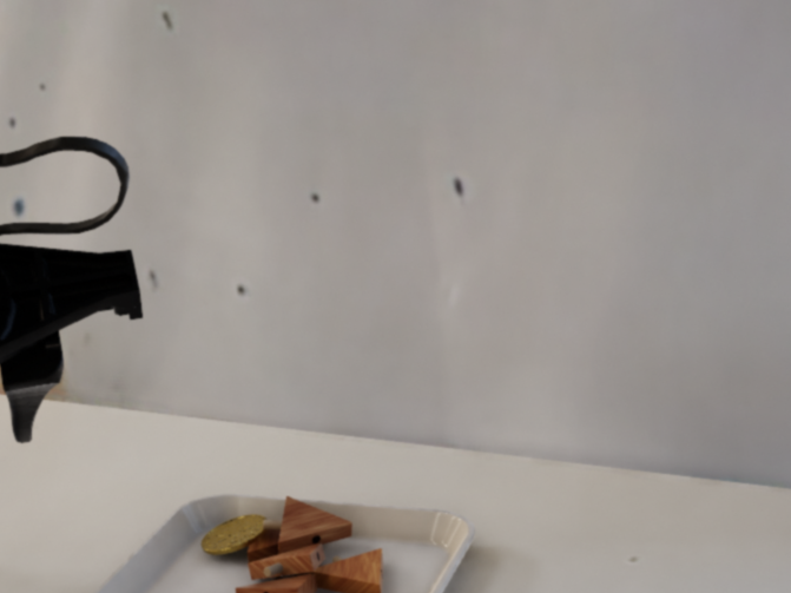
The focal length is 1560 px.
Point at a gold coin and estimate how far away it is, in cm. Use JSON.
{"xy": [239, 529], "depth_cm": 86.5}
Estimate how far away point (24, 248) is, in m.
0.605
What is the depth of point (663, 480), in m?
0.890
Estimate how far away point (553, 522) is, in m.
0.856
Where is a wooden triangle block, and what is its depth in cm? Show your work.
Position in the image: (349, 570)
Endpoints: (315, 574), (383, 574)
Span in pixels = 383 - 315 = 68 px
True span: about 3.6 cm
Distance = focal length * true span / span in pixels = 1560 * 3.6 / 68 = 82.6 cm
